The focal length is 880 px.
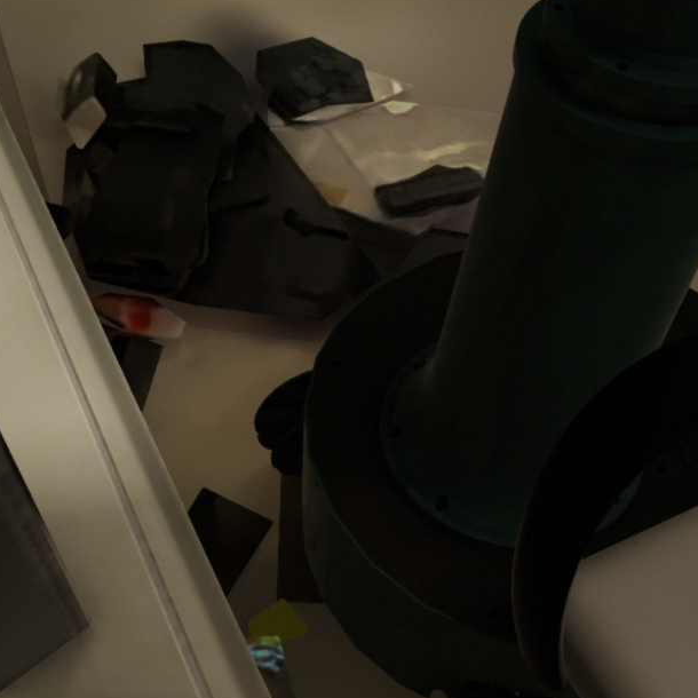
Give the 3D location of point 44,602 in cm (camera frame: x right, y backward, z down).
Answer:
(-7.1, -19.8, 5.9)

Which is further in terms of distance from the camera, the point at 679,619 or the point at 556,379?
the point at 556,379

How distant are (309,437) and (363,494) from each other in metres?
0.080

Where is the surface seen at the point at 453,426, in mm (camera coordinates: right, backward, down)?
(89, -764, 67)

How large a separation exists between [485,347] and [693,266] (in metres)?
0.152

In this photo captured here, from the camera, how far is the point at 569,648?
22.72 inches

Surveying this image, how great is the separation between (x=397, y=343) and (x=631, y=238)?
39.7 cm

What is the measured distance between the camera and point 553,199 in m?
0.558

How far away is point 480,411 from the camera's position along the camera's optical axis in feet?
2.373

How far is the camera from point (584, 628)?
572 mm

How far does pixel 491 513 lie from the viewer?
2.573 ft

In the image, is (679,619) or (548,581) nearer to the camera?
(548,581)

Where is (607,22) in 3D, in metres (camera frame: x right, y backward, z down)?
(0.137, -0.502, -0.173)

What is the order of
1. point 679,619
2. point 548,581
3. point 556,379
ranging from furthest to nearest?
point 556,379, point 679,619, point 548,581

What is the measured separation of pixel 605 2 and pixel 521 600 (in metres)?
0.342

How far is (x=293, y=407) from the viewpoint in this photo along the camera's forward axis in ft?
3.517

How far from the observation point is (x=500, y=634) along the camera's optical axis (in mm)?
738

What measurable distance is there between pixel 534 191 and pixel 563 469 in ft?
0.591

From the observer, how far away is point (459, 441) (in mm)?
766

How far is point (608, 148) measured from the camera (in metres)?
0.513

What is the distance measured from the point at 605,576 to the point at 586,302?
18.2cm

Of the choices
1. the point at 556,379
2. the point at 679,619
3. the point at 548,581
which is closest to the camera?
the point at 548,581
